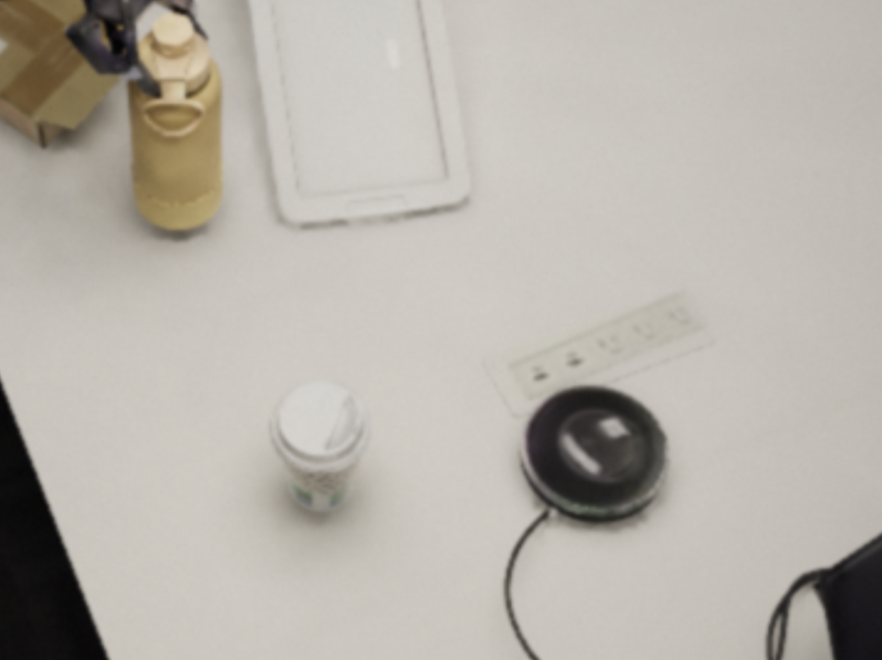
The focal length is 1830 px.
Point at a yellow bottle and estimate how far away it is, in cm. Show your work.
Position in the image: (189, 198)
Endpoints: (131, 147), (221, 142)
Size in the image = sqrt((221 - 131)^2 + (147 - 142)^2) = 90 px
Real size ≈ 8.9 cm
Distance from the camera = focal length * real size / size in the image = 1830 * 8.9 / 90 = 181.0 cm
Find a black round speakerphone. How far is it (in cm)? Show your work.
Position in the image: (571, 468)
Endpoints: (519, 454), (668, 454)
Size in the image = 668 - 519 = 149 px
Real size ≈ 13.7 cm
Distance from the camera = focal length * real size / size in the image = 1830 * 13.7 / 149 = 168.3 cm
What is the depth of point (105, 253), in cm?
190.5
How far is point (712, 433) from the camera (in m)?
1.745
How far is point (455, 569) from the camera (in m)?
1.683
